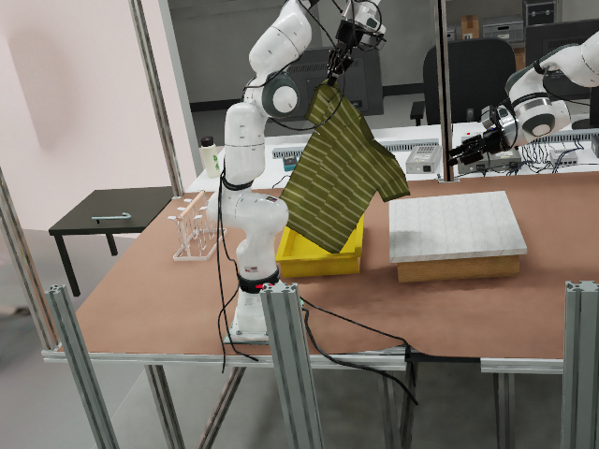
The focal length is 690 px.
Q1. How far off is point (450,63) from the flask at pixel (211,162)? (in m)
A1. 1.33

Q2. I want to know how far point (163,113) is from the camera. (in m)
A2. 2.91

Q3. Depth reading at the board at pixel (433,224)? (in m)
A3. 2.25

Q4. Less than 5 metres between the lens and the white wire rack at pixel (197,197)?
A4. yes

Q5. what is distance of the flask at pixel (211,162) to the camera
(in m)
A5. 3.22

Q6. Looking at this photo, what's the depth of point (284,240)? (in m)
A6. 2.36

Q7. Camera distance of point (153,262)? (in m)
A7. 2.52

